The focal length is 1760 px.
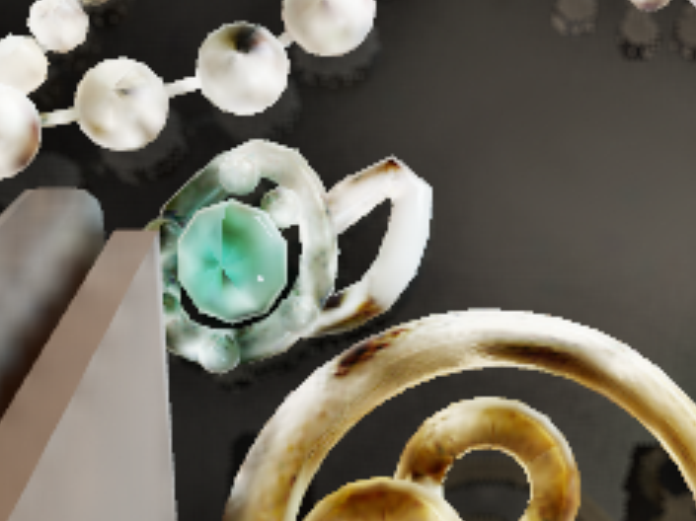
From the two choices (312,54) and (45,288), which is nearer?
(45,288)

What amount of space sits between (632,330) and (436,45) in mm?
25

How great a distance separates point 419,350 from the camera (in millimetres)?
88

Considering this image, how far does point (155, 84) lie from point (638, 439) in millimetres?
40

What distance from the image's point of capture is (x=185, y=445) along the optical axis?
4.70 inches

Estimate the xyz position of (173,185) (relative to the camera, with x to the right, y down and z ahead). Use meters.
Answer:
(-0.012, -0.005, 0.124)

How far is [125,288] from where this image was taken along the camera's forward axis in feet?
0.242

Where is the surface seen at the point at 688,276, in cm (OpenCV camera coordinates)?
(2.3, 0.1, 12.0)

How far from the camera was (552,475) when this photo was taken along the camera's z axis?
0.086 metres

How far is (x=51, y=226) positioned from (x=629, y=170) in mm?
56

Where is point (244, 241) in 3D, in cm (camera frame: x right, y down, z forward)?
(-0.7, -0.1, 11.7)

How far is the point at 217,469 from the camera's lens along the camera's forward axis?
119 millimetres

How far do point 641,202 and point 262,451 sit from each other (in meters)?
0.046

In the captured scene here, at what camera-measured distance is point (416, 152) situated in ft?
0.405

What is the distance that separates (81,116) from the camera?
119 mm

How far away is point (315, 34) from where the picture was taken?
0.119 meters

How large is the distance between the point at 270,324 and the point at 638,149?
0.029m

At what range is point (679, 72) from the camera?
0.123m
